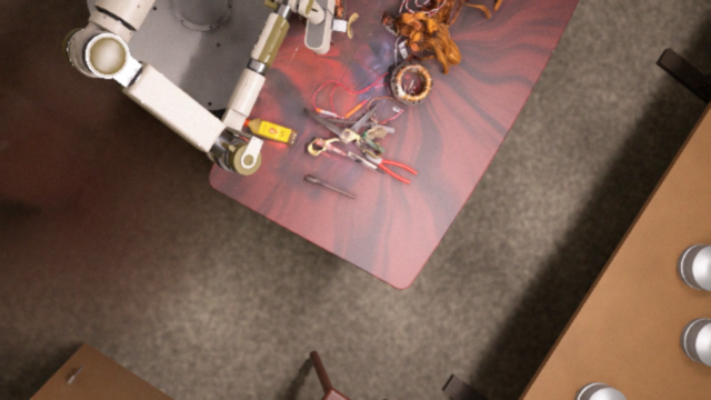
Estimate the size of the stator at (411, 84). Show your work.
Physical size ≈ 11.8 cm
Edge pixels: (411, 61), (411, 105)
Size in the image = 105 − 61 = 44 px
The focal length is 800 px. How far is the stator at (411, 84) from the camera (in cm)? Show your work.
Distance from the camera = focal length × physical size ÷ size in the image = 800 × 11.8 ÷ 44 = 214.5 cm
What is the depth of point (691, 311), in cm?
234.9
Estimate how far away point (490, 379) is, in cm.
300.9
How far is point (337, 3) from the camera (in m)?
2.117
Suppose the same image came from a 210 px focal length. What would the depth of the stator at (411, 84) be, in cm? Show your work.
Distance from the camera = focal length × physical size ÷ size in the image = 210 × 11.8 ÷ 44 = 56.3 cm
